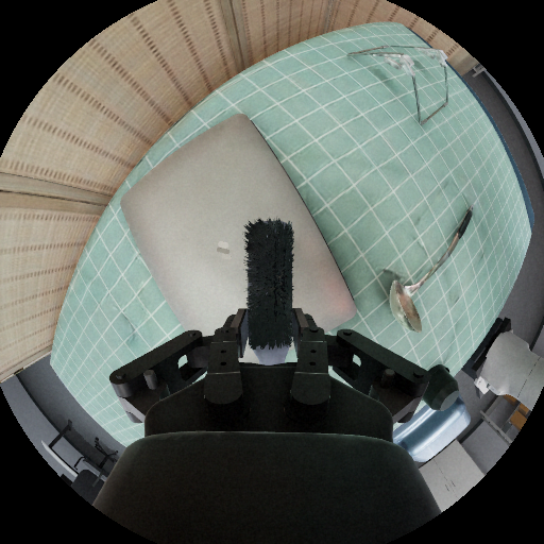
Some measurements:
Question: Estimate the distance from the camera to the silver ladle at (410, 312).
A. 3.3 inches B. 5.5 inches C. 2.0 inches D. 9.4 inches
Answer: D

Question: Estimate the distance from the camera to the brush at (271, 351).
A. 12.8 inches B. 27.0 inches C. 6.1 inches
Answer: C

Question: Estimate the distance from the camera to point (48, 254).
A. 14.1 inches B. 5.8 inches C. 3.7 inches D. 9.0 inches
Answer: D

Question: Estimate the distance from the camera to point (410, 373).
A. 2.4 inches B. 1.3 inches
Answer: A

